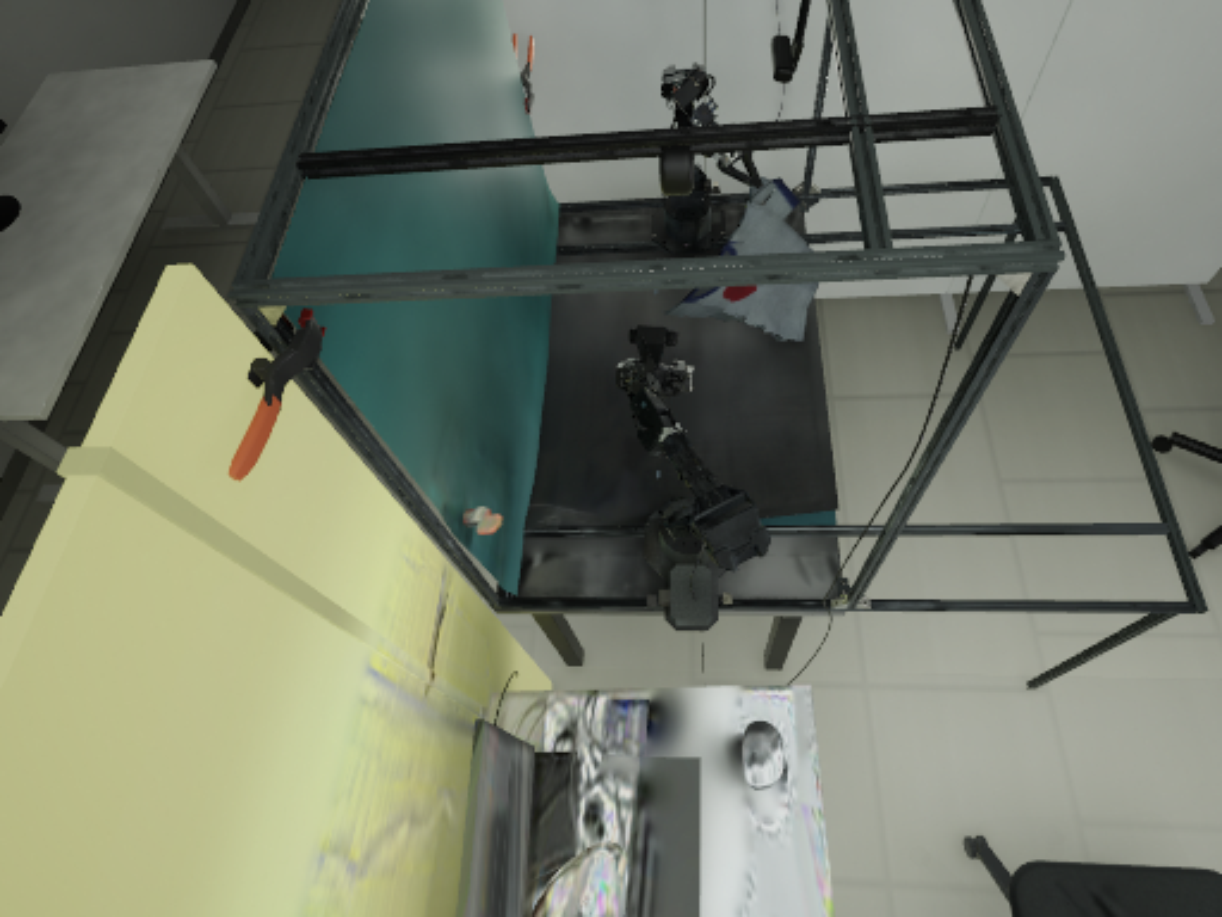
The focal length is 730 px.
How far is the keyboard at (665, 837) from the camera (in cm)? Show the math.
Real span ~ 12.5 cm
Opposite edges: (633, 837), (701, 837)
Span in pixels = 701 - 633 = 68 px
Depth = focal length * real span / span in pixels = 730 * 12.5 / 68 = 134.2 cm
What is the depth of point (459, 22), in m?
1.34
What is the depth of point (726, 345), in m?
1.87
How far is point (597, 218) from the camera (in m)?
2.14
